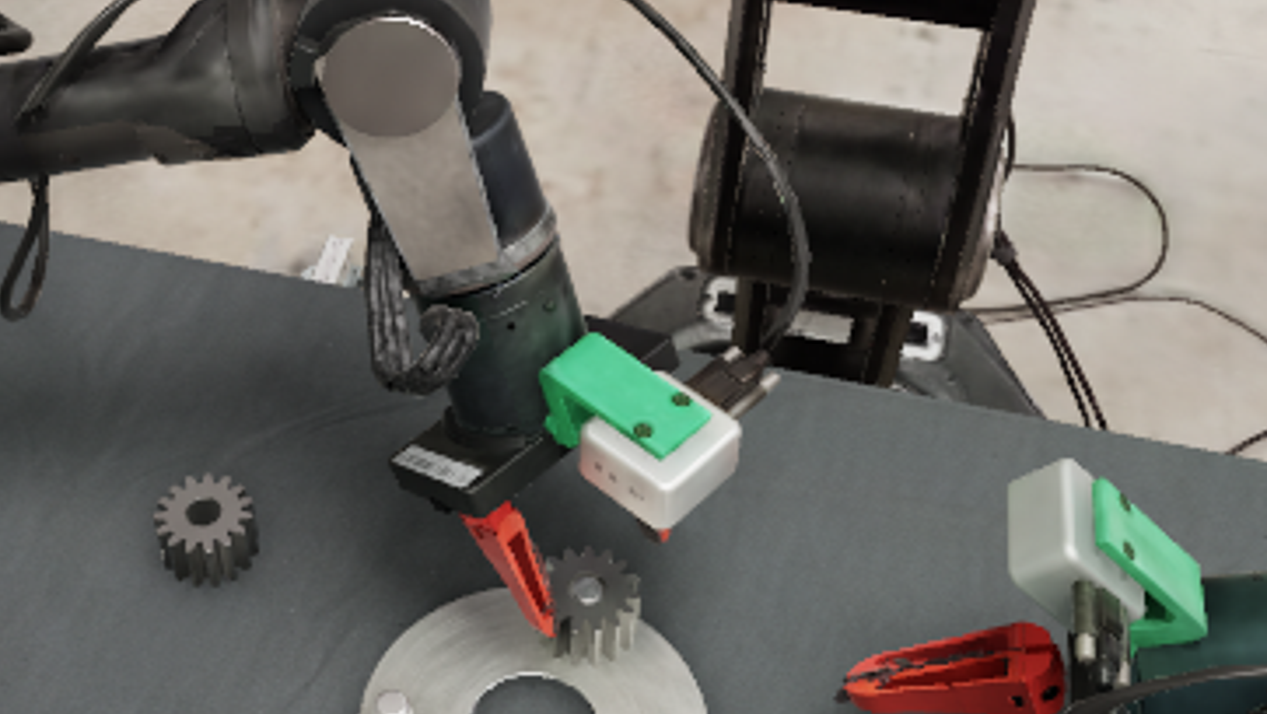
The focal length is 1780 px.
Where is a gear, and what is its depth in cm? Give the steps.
Pixel: (194, 540)
Edge pixels: (199, 483), (216, 587)
Span in pixels = sqrt((216 - 199)^2 + (587 - 483)^2) = 105 px
True span ≈ 4.5 cm
Depth = focal length * true span / span in pixels = 1780 * 4.5 / 105 = 76.3 cm
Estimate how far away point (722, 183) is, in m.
1.100
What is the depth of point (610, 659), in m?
0.714
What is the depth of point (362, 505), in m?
0.784
